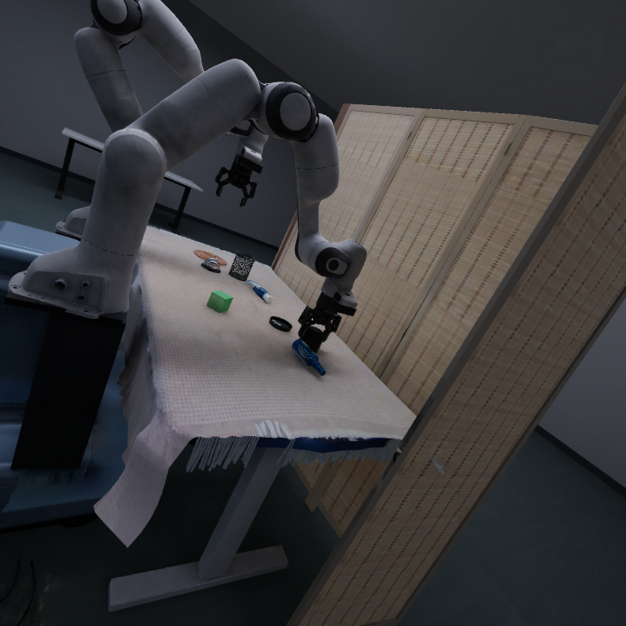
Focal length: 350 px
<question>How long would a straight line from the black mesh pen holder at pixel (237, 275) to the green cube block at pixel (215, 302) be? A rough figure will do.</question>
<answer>Looks like 0.44 m.</answer>
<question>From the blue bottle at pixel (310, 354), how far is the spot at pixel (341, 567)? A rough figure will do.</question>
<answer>That's roughly 0.56 m.</answer>
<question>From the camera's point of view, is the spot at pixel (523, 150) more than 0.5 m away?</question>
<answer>yep</answer>
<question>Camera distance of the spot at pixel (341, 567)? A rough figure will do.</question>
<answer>Estimated at 0.91 m.</answer>
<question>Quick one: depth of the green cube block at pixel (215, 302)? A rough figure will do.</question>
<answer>Somewhere near 1.08 m.</answer>
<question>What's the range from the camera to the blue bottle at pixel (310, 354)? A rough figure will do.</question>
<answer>Estimated at 1.00 m.</answer>
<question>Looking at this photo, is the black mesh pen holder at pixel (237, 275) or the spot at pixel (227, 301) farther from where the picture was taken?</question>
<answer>The black mesh pen holder at pixel (237, 275) is the farther one.</answer>
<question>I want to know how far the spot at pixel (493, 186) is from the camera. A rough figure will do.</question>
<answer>I'd estimate 1.16 m.</answer>
